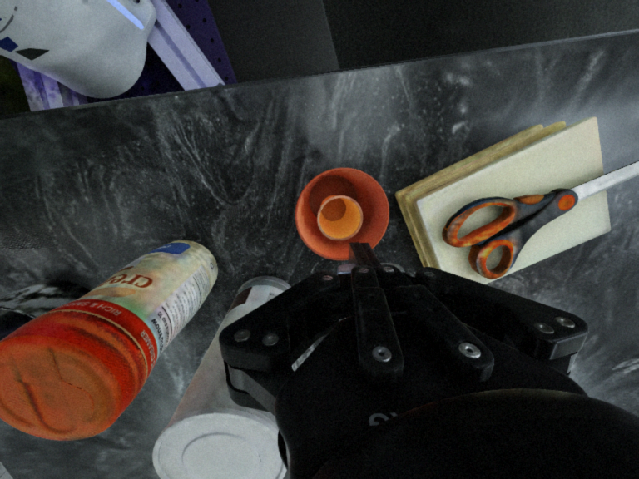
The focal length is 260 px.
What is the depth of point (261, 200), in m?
0.28
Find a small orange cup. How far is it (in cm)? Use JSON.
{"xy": [337, 225], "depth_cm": 26.9}
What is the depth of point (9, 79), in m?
0.39
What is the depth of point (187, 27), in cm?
37.0
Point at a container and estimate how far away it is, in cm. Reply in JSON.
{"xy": [103, 370], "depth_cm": 13.4}
